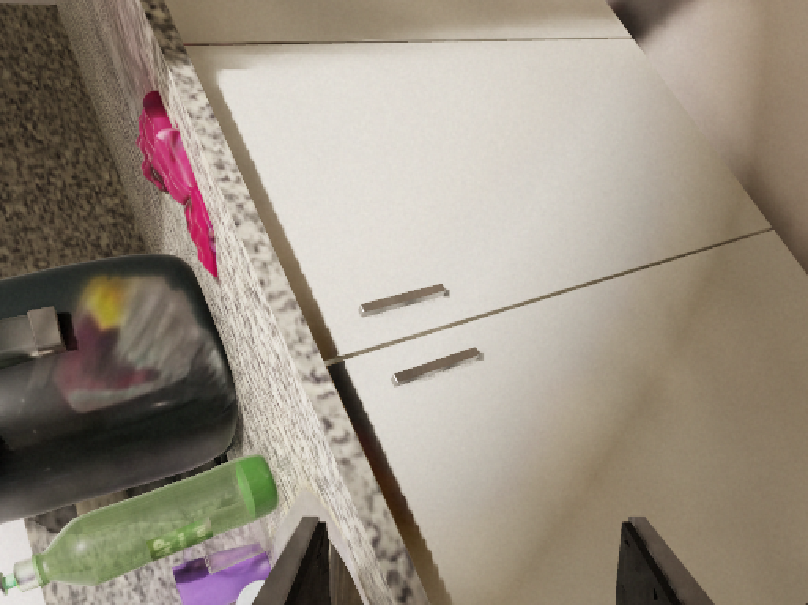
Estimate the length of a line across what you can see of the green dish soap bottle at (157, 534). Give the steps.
Actual span ≈ 7.9 cm
Opposite edges: (141, 494), (166, 557)
Span in the image = √((166 − 141)² + (557 − 494)²) = 68 px
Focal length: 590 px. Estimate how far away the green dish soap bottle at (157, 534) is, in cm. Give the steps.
Depth = focal length × actual span / span in the image = 590 × 7.9 / 68 = 68.5 cm
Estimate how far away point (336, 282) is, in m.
0.603
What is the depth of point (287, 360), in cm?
52.7
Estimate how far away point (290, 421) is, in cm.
57.8
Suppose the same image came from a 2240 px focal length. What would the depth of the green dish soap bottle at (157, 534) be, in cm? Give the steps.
Depth = focal length × actual span / span in the image = 2240 × 7.9 / 68 = 260.2 cm
